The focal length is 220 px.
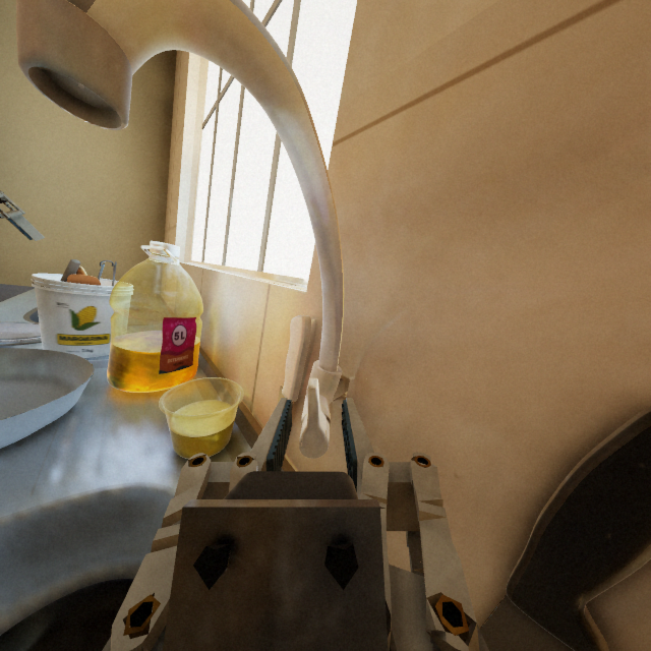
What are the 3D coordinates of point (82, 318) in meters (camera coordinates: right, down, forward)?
(-0.606, -0.017, 0.552)

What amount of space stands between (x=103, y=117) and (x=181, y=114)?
161.0cm

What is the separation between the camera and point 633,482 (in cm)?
9.3

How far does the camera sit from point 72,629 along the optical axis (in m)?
0.242

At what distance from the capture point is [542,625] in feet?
0.373

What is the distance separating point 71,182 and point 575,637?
208.8cm

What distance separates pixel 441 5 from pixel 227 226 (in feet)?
2.353

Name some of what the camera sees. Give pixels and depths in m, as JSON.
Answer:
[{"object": "tap handle", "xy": [315, 430], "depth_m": 0.154}, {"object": "white handled knife", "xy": [301, 333], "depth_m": 0.262}, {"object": "white tap spout", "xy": [96, 37], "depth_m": 0.056}]

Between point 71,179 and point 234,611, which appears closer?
point 234,611

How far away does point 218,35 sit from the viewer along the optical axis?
77mm

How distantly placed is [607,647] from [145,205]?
2060mm

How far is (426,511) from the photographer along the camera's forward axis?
0.068m

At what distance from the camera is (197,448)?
1.088 feet

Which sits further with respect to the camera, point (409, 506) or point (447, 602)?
point (409, 506)

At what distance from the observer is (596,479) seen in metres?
0.100

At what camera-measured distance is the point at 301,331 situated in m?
0.262

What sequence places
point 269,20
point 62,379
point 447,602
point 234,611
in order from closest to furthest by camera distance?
1. point 234,611
2. point 447,602
3. point 62,379
4. point 269,20

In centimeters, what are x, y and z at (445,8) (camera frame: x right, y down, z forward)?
(9.4, -24.9, 17.3)
